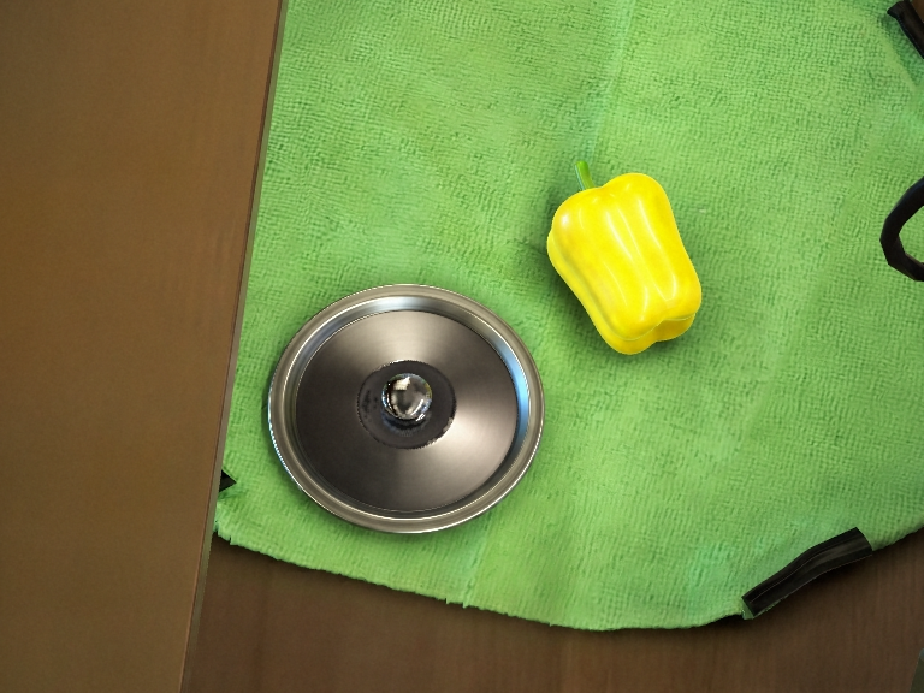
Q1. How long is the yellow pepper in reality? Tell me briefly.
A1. close to 72 mm

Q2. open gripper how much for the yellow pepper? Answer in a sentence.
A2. I'd estimate 46 mm.

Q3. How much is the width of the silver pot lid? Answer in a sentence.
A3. My estimate is 98 mm.

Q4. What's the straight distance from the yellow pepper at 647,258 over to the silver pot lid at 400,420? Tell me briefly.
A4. Best guess: 105 mm.

